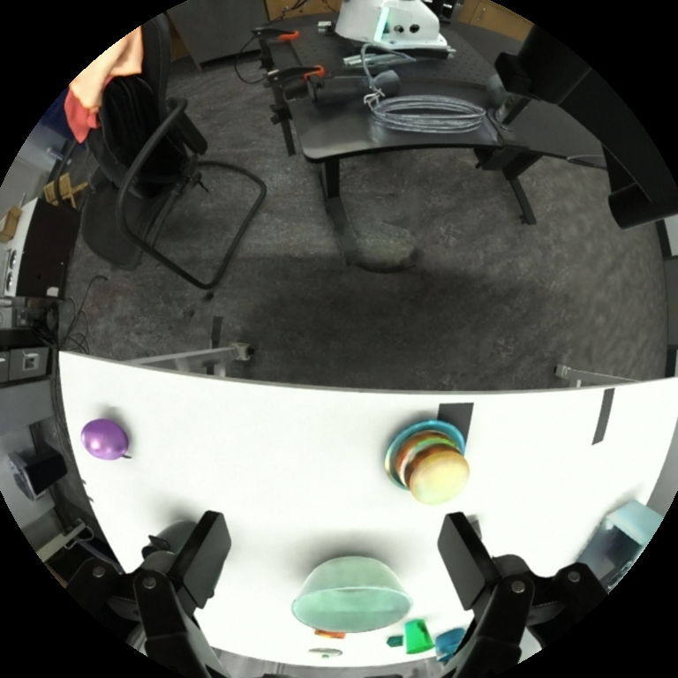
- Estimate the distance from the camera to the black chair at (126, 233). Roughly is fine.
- 0.44 metres.
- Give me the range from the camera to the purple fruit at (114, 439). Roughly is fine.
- 0.23 metres.
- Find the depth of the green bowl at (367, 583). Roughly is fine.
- 0.20 metres.
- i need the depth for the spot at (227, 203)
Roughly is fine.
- 1.02 metres.
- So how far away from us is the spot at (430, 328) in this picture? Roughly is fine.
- 1.05 metres.
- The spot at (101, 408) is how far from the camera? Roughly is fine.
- 0.26 metres.
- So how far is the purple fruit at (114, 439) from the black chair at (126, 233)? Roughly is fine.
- 0.51 metres.
